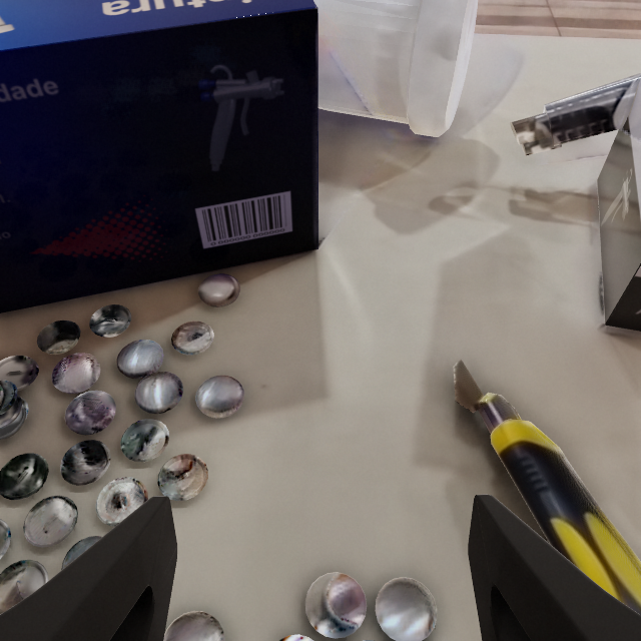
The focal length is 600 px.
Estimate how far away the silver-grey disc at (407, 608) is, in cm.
20.7
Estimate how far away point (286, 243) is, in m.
0.319
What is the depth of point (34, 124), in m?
0.233
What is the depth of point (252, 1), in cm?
23.3
